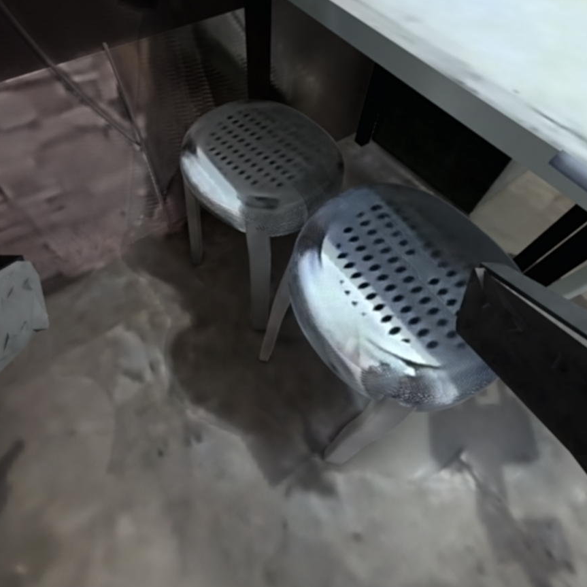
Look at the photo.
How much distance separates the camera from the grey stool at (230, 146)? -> Around 647 millimeters
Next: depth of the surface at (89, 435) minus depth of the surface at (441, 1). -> Around 423 millimeters
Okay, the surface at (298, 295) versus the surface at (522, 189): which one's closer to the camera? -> The surface at (298, 295)
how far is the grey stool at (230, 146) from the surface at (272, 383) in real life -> Around 557 millimeters
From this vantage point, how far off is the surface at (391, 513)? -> Around 774 millimeters
